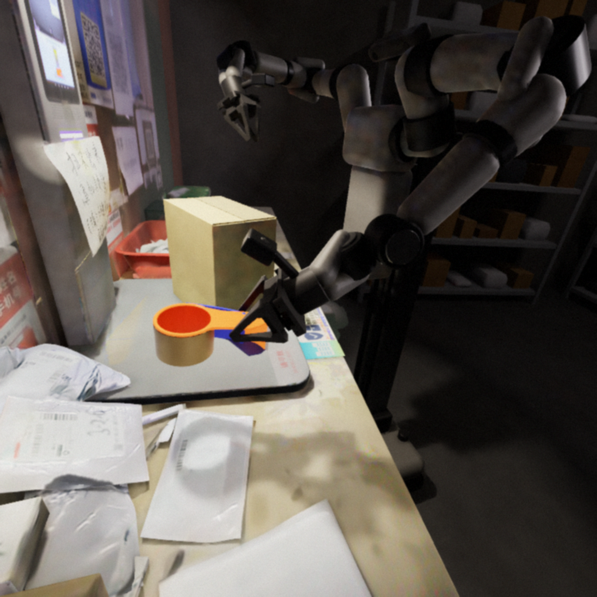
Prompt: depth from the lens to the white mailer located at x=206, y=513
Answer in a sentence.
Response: The range from the camera to the white mailer located at x=206, y=513 is 42.2 cm.

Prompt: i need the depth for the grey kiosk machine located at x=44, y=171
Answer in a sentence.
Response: The scene depth at the grey kiosk machine located at x=44, y=171 is 52.4 cm.

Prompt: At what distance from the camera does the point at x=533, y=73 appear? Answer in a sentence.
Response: The picture puts the point at x=533, y=73 at a depth of 37.0 cm.

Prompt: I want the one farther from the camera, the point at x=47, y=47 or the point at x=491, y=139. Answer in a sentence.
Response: Given the point at x=47, y=47 and the point at x=491, y=139, the farther one from the lens is the point at x=47, y=47.

